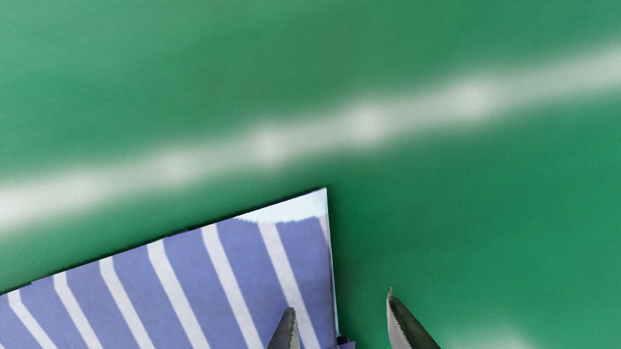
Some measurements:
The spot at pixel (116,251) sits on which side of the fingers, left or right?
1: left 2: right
1
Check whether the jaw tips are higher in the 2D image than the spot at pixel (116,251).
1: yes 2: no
2
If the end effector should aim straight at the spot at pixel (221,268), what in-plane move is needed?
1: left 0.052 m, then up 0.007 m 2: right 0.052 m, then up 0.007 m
1
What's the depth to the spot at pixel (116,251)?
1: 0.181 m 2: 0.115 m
2
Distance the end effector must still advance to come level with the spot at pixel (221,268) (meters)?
0.015 m
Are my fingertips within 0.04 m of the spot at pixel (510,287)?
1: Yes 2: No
2
